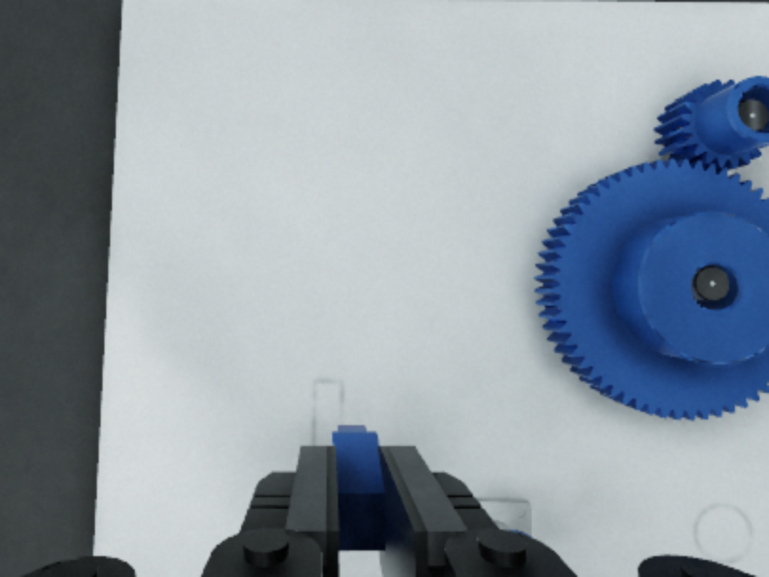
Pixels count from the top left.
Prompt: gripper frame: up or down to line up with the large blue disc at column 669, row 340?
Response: Up

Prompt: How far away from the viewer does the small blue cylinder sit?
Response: 11.6 cm

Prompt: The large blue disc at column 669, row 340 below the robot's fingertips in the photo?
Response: No

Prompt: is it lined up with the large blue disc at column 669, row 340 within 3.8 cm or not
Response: No

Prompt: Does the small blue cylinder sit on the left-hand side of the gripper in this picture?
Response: No

